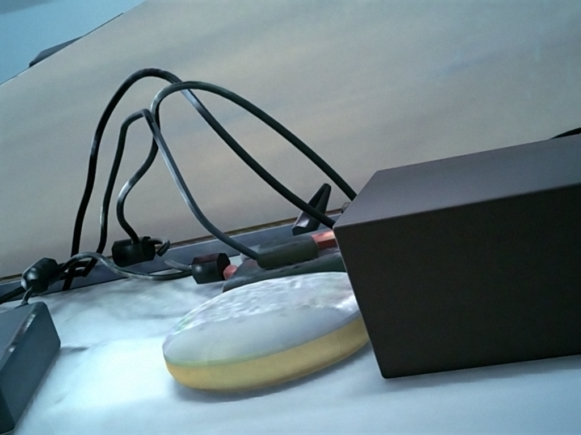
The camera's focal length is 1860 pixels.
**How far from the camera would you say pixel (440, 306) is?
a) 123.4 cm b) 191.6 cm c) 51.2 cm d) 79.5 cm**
d

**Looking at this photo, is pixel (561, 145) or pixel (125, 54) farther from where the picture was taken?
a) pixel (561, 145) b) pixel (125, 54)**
b

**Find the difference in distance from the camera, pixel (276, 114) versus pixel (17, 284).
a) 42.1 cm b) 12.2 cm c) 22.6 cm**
c

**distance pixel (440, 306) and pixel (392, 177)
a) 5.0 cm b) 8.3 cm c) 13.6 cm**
b

